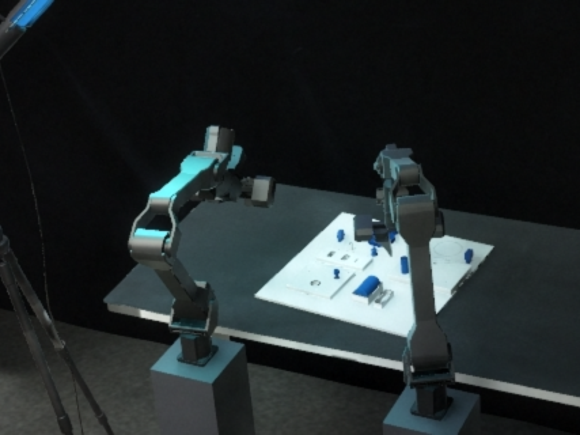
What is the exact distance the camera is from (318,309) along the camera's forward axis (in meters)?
2.89

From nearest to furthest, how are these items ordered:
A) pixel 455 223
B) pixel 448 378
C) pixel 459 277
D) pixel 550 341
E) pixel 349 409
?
pixel 448 378 < pixel 550 341 < pixel 459 277 < pixel 455 223 < pixel 349 409

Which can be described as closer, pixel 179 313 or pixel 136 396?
pixel 179 313

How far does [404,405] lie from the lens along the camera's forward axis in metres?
2.60

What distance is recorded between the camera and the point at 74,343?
4417 millimetres

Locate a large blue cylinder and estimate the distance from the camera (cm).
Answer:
(367, 287), 289.4 cm

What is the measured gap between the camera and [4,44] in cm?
277.1

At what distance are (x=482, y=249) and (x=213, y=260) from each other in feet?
1.96

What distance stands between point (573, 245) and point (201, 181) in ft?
2.89

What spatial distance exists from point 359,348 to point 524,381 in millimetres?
340

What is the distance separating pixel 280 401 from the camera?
13.339ft

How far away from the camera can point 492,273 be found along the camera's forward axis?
2969 millimetres

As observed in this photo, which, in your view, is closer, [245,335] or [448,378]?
[448,378]

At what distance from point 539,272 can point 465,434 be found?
1.733 ft

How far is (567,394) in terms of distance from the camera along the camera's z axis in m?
2.59

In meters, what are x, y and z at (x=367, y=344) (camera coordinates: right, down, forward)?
(0.155, 0.254, 2.780)

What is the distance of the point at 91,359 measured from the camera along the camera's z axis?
433.1cm

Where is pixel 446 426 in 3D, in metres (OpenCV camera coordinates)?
(0.285, 0.381, 2.540)
